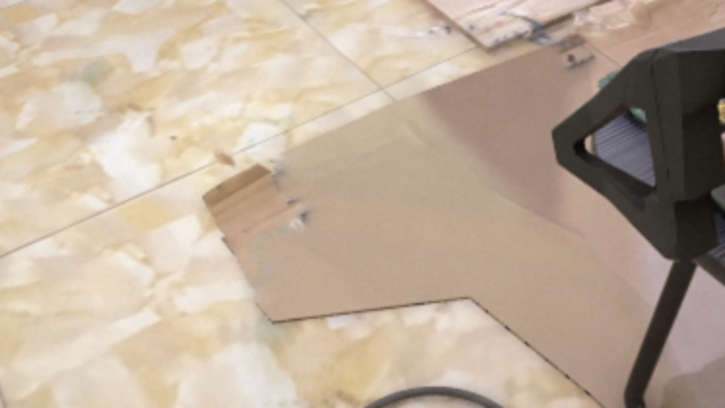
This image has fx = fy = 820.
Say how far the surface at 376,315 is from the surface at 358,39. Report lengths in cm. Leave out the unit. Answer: 45.6
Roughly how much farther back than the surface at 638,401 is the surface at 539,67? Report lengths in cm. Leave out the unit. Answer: 37.0
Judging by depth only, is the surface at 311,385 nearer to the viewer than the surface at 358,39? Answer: yes
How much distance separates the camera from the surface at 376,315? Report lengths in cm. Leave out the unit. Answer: 73.1
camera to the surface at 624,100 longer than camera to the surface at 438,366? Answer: no
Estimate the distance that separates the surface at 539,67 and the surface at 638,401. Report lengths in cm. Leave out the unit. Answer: 48.4
